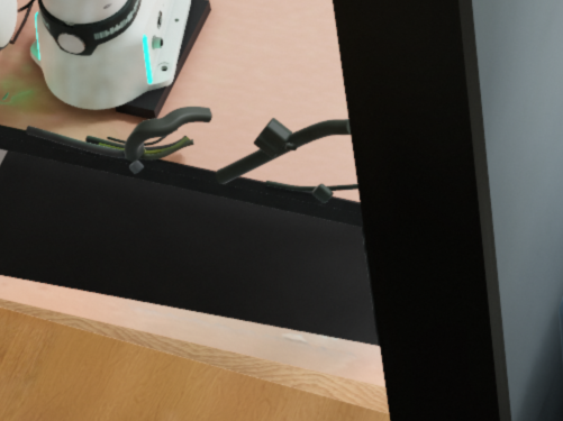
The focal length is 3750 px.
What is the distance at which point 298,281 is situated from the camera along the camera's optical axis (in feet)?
16.788

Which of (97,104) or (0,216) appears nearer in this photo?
(97,104)

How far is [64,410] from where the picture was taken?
13.621ft

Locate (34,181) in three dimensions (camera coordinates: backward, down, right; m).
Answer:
(-5.279, -0.041, -0.348)

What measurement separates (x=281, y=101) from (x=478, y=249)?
72.09 inches

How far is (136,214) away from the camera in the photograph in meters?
5.221

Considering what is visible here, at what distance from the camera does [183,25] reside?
465.3 cm

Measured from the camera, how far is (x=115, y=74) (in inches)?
179.54

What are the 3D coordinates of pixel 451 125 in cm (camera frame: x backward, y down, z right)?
(-266.8, -6.1, 12.0)

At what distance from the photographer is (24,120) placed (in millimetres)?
4614

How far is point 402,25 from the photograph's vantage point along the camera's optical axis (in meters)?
2.601

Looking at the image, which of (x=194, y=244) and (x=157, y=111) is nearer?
(x=157, y=111)

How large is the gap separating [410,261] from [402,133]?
15.0 centimetres

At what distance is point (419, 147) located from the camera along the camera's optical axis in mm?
2701

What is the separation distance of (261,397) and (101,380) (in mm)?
183

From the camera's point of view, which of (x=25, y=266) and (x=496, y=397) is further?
(x=25, y=266)

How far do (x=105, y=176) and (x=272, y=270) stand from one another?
30.1 cm
